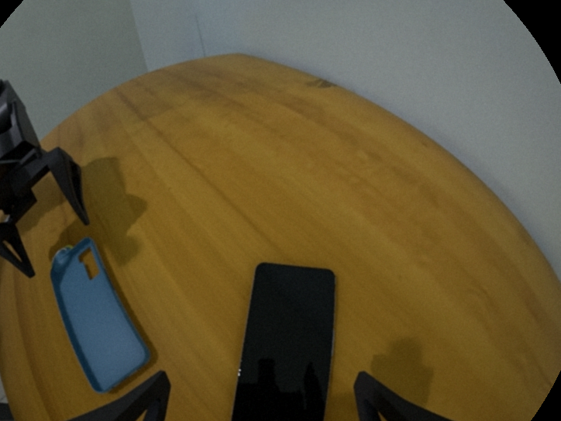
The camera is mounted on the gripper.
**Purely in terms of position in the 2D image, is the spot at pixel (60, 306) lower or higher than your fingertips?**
The spot at pixel (60, 306) is higher in the 2D image.

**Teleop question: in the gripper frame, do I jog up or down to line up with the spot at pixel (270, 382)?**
You'd move down.

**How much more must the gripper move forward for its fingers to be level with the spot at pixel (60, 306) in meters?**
Around 0.074 meters to go.

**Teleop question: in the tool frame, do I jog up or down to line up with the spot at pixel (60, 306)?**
You'd move down.

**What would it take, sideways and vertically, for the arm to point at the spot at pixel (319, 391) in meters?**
0.046 meters right and 0.063 meters down, roughly.

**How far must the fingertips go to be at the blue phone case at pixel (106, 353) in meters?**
I estimate 0.171 meters.

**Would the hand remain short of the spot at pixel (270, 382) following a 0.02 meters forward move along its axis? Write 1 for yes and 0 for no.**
1

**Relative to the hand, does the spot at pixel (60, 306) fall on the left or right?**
Left, that's it.

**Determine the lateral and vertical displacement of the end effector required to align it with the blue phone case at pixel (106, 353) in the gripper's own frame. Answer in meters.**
Go 0.152 meters left and 0.058 meters down.

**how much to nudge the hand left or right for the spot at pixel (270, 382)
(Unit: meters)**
About 0.007 meters right, I think.

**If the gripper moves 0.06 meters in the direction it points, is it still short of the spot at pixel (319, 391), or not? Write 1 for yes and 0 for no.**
0

